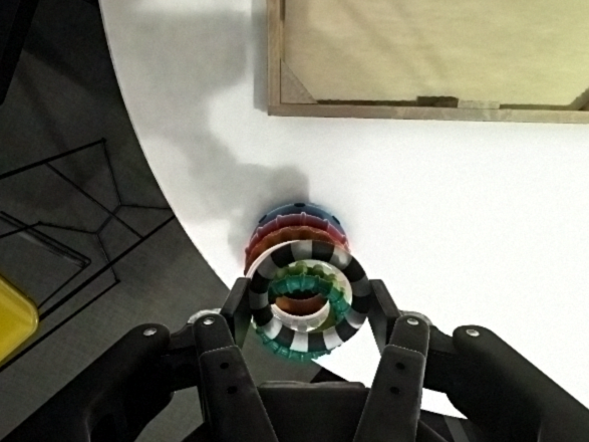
**Question:** need distance pixel (339, 300) to the green ring at (278, 288)
Roughly is fine. Tell me briefly.
**Answer:** 4 cm

**Question:** I'd like the distance from the camera to the green ring at (278, 288). Roughly is fine. Answer in a sentence.
**Answer:** I'd say 19 cm.

**Question:** What distance separates pixel (442, 280) from the camera? Roughly is fine. Tell me briefly.
**Answer:** 32 cm or so.

**Question:** I'd like the distance from the camera to pixel (417, 144). Roughly is fine. Tell me briefly.
**Answer:** 28 cm from the camera.

